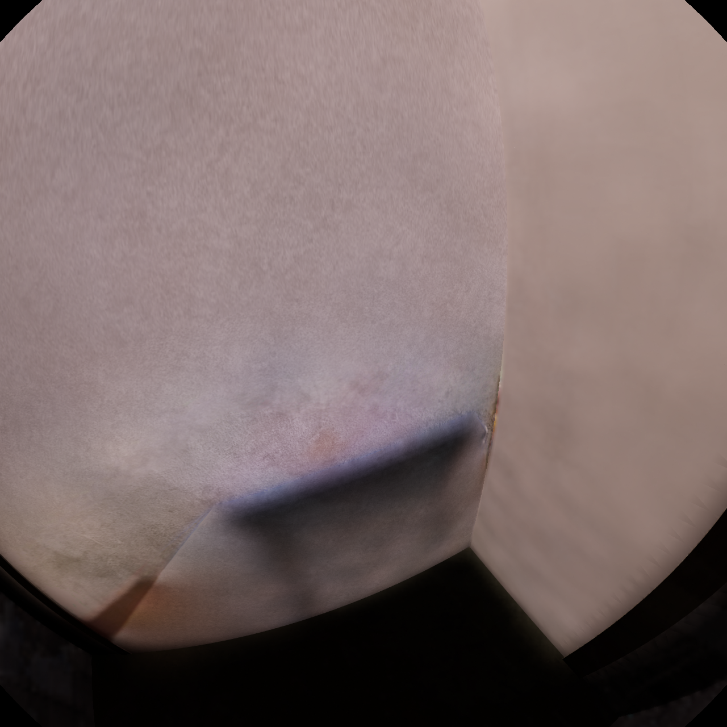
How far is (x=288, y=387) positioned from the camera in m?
0.539

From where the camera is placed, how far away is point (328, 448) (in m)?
0.624

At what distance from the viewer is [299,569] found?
75.2 cm

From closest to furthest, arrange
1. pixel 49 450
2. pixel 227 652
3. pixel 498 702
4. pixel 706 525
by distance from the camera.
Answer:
pixel 706 525 < pixel 49 450 < pixel 498 702 < pixel 227 652

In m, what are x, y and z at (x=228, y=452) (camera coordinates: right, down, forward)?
(-0.237, 0.157, 0.541)

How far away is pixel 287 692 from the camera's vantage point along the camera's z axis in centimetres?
64.5

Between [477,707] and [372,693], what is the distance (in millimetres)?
314

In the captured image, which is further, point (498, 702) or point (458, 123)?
point (498, 702)

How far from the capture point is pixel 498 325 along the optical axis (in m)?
0.679

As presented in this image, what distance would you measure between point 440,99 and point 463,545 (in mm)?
1301

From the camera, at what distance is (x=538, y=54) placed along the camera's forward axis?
0.337 meters

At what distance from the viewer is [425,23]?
0.356 metres

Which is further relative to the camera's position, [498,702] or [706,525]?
[498,702]

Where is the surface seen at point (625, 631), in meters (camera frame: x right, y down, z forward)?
(0.594, 0.608, 0.412)

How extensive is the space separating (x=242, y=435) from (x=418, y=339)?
357mm

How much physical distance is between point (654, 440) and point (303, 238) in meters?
0.640

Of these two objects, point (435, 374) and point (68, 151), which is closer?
point (68, 151)

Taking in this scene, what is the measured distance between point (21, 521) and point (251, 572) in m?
0.581

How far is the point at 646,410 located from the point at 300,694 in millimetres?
1151

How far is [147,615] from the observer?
625 millimetres

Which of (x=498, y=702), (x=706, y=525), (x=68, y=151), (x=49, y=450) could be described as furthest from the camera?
(x=498, y=702)

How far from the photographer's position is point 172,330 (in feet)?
1.401

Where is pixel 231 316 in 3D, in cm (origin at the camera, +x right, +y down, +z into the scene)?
(-19.2, -6.8, 45.7)
